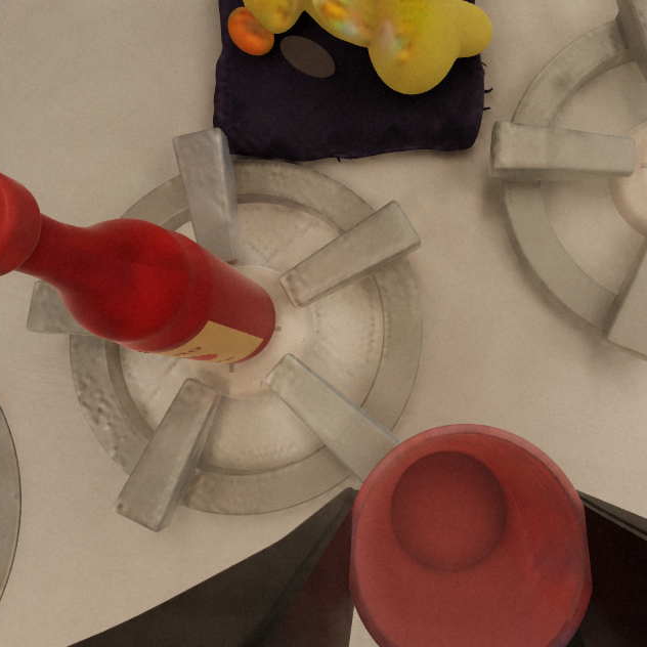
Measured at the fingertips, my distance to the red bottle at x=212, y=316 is 7 cm.
